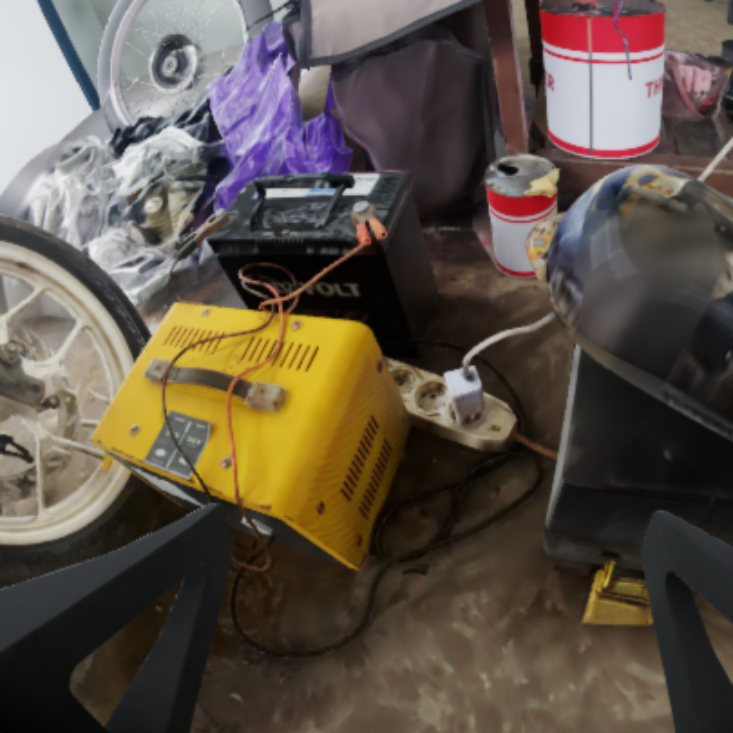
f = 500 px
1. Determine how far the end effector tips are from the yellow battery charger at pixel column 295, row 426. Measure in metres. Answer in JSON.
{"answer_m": 0.36}
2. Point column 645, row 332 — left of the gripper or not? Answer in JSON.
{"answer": false}
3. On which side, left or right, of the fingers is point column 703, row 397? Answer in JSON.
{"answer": "right"}
